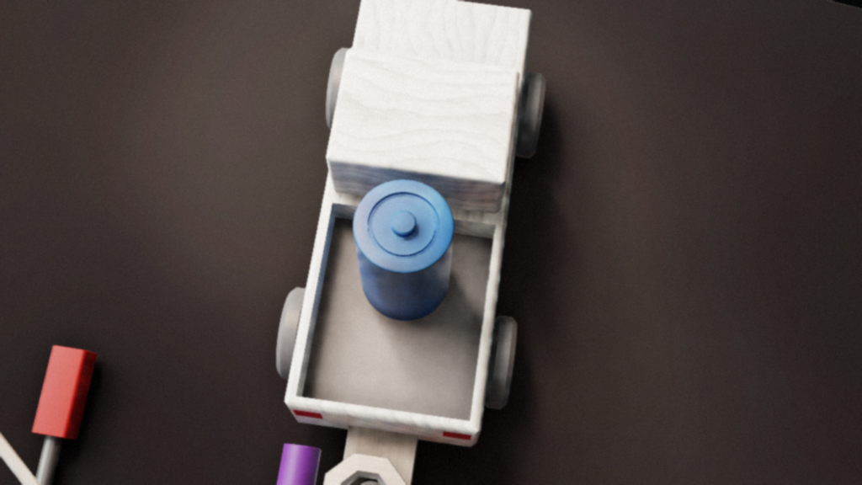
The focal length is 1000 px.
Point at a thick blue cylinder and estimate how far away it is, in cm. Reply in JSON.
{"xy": [412, 237], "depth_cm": 32.9}
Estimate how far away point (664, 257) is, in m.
0.426
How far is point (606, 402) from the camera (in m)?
0.404
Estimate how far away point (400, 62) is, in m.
0.364
